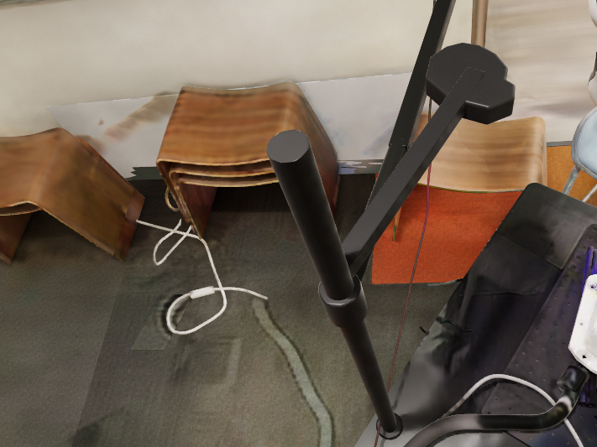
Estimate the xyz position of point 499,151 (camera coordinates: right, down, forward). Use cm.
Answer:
(65.0, -23.4, 170.6)

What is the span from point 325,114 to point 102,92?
0.837m

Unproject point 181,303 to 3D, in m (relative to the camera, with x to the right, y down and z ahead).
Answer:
(-0.449, 0.311, 2.107)

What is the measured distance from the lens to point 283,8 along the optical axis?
5.520 ft

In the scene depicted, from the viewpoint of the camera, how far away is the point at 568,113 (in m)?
2.186

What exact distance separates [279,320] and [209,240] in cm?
50.2

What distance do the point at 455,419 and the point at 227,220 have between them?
158.2 centimetres

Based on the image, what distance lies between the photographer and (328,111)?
78.75 inches

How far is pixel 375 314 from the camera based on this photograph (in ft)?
6.191

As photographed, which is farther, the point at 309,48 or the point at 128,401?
the point at 128,401

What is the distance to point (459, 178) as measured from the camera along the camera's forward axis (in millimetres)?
1686

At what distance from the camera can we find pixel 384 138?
6.786ft

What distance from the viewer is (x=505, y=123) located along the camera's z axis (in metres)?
1.768

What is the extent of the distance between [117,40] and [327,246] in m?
1.735

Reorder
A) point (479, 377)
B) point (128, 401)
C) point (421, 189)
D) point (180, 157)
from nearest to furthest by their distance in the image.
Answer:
point (479, 377) → point (180, 157) → point (128, 401) → point (421, 189)

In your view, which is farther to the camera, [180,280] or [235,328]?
[180,280]

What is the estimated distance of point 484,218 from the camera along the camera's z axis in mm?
2000
